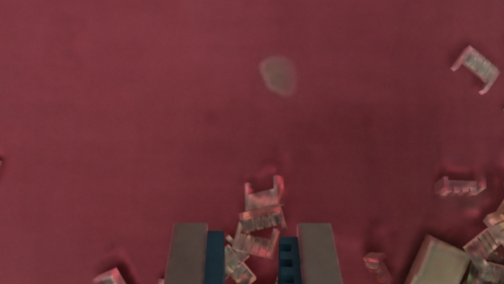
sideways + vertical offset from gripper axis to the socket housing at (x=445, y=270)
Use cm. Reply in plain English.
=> To line the gripper up with the socket housing at (x=445, y=270) in its own frame, it should move 5.3 cm right and 4.3 cm down.
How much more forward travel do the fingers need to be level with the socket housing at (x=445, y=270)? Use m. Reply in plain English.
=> Counting only the direction the gripper points, the socket housing at (x=445, y=270) is ahead of the jaw tips by 0.052 m.
